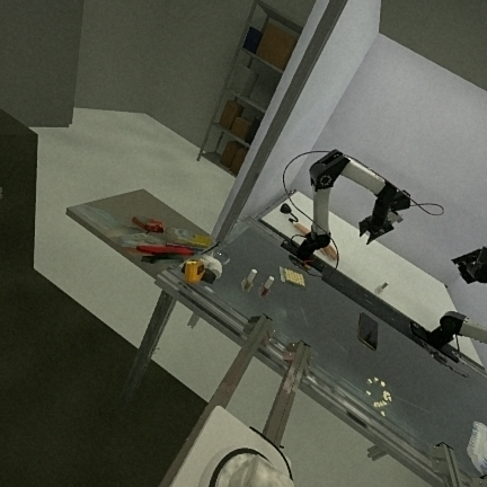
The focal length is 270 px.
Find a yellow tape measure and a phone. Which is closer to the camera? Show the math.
Yellow tape measure: pixel (195, 267), depth ≈ 68.5 cm
Phone: pixel (371, 339), depth ≈ 85.9 cm
Depths: 68.5 < 85.9
Closer: yellow tape measure
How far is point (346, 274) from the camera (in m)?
1.18
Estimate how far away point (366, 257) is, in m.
1.45
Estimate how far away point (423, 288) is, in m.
1.48
